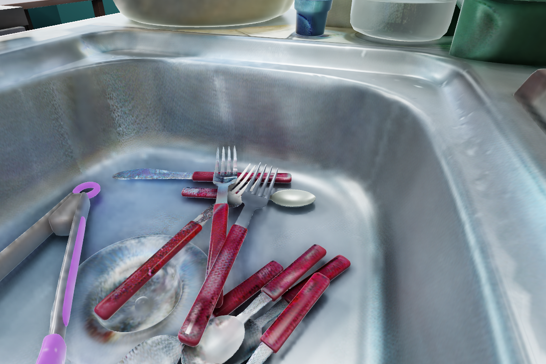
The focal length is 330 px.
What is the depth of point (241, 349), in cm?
19.6
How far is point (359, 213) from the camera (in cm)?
29.6
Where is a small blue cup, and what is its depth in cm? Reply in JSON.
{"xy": [311, 19], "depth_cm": 36.0}
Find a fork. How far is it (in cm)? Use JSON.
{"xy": [197, 327], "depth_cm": 18.5}
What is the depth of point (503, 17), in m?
0.255
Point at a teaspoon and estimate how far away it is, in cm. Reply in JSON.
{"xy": [225, 330], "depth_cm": 19.9}
